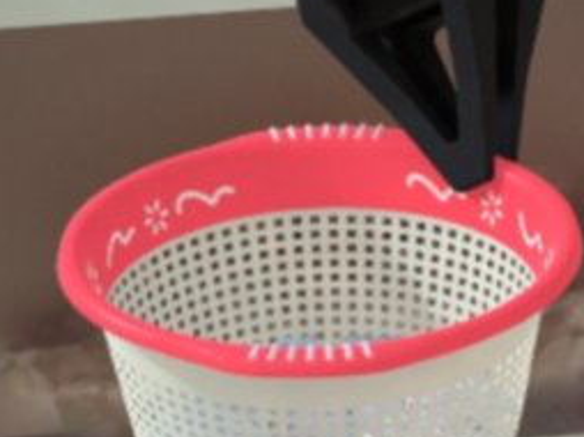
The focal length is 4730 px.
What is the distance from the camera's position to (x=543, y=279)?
4.631 ft

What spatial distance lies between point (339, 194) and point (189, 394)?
127mm

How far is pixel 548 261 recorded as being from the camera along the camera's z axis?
1.448m

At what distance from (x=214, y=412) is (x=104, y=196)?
0.101 metres

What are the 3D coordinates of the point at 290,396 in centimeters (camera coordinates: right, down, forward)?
(0.0, 5.2, 139.3)

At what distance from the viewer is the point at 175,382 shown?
4.621 ft

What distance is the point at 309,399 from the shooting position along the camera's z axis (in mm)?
1393

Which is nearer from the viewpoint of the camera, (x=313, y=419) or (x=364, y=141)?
(x=313, y=419)

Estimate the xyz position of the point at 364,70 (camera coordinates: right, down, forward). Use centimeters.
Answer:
(2.3, -4.7, 149.5)

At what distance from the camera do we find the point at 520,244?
4.836ft

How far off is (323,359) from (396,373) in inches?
1.16

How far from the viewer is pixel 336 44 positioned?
149.7cm

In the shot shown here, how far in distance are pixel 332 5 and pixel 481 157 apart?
6.8cm

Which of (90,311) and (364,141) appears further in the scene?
(364,141)

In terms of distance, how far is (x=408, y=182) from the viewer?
4.935 ft

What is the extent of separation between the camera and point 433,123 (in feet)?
4.889
